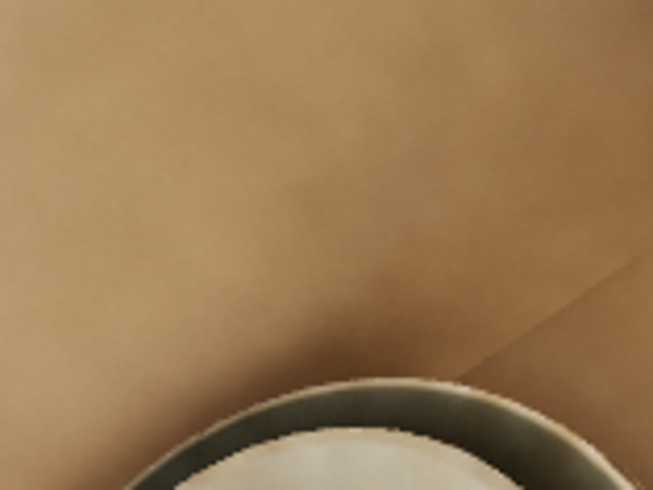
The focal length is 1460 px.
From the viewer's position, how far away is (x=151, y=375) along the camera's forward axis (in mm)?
180

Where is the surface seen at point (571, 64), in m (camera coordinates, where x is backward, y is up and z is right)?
(-0.173, 0.022, 0.029)

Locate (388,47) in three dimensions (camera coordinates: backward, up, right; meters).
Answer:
(-0.159, 0.021, 0.007)

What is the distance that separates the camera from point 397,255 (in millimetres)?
185

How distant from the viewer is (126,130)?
152mm

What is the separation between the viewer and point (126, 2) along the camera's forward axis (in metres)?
0.14

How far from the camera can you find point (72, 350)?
6.74 inches

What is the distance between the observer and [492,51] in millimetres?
166

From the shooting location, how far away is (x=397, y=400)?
181mm

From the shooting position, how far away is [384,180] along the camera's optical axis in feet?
0.57

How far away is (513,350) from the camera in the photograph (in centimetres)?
21.0
